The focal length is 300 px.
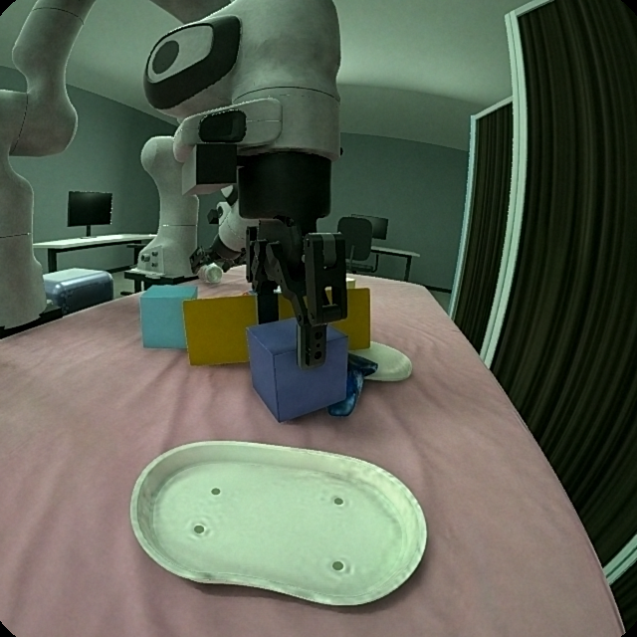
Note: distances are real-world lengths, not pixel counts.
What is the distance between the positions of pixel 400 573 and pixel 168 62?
1.199ft

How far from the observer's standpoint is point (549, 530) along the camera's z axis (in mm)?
131

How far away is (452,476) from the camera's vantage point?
0.198 meters

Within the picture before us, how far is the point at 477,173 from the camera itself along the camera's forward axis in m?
1.406

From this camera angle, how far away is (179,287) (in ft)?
1.311

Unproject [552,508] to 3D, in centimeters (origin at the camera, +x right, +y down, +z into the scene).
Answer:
(18.0, 14.6, 15.0)

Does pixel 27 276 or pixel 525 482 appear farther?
pixel 27 276

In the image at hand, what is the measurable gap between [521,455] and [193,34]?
1.482 feet

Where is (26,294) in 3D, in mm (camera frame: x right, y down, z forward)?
(-468, -39, 324)

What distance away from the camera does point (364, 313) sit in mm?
368

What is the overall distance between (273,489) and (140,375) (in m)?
0.209

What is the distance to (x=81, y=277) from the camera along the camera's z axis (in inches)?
23.38

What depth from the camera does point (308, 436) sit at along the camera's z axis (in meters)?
0.239

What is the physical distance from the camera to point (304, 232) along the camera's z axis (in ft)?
0.684

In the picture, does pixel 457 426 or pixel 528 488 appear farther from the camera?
pixel 457 426

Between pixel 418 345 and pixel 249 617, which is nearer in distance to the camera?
pixel 249 617

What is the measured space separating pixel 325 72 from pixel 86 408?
347mm
